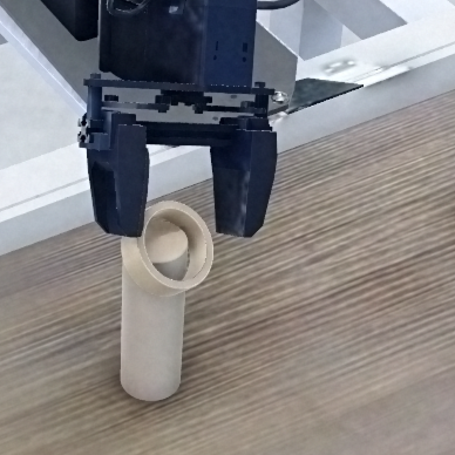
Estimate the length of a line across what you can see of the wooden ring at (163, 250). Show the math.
True size ≈ 4.3 cm
Edge pixels: (126, 269), (208, 228)
Size in pixels = √((208 − 126)² + (269 − 228)²) = 92 px
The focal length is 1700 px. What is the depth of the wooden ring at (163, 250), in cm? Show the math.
Distance from the camera = focal length × true size ÷ size in pixels = 1700 × 4.3 ÷ 92 = 79.5 cm
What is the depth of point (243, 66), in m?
0.733
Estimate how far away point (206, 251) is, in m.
0.768
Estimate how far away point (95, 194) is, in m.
0.754
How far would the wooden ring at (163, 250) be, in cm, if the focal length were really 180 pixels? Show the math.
Distance from the camera = focal length × true size ÷ size in pixels = 180 × 4.3 ÷ 92 = 8.4 cm
